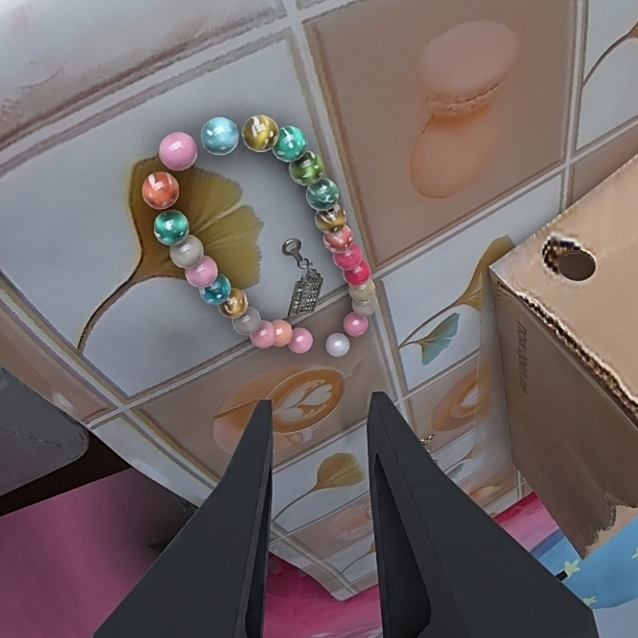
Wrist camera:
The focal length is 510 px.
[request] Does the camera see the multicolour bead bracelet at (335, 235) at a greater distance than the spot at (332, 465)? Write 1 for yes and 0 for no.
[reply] 0
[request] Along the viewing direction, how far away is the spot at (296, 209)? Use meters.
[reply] 0.148 m
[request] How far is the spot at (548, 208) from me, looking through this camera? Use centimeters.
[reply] 21.1 cm
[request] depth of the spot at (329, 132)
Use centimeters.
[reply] 13.4 cm
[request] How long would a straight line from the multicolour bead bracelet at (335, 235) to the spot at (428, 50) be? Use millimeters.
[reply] 62 mm
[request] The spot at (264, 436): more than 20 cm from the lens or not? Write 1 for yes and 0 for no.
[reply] 0
